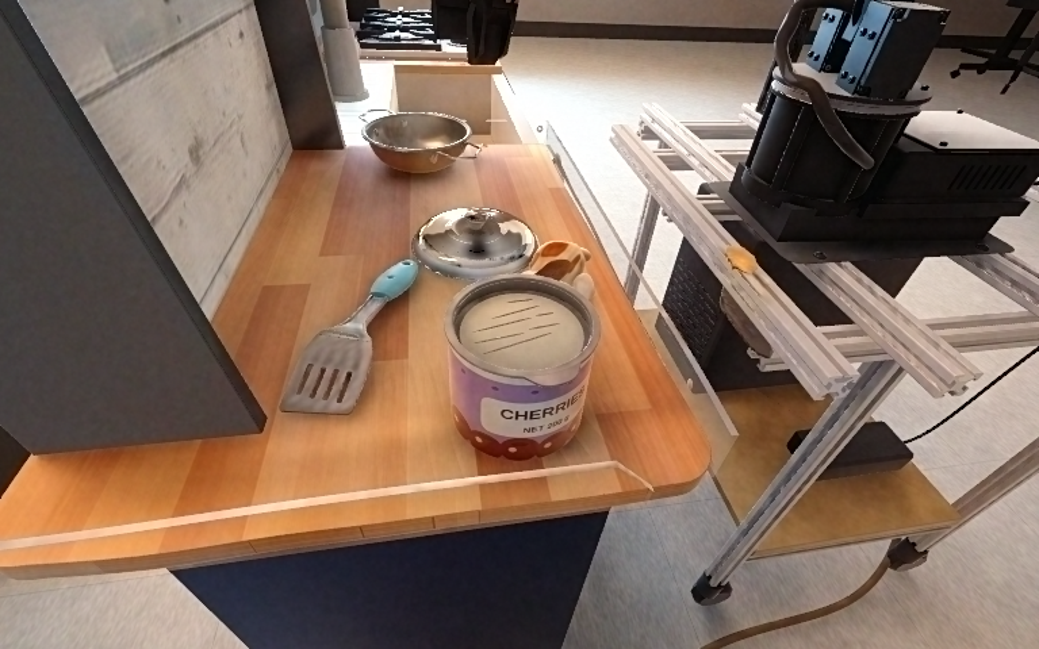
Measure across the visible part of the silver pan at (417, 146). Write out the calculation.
Real size: about 9.7 cm
Edges: (364, 138), (478, 146)
Size in the image = sqrt((478 - 364)^2 + (146 - 138)^2) = 114 px
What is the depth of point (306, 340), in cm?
25.7
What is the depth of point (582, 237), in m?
0.35
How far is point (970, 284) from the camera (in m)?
1.30
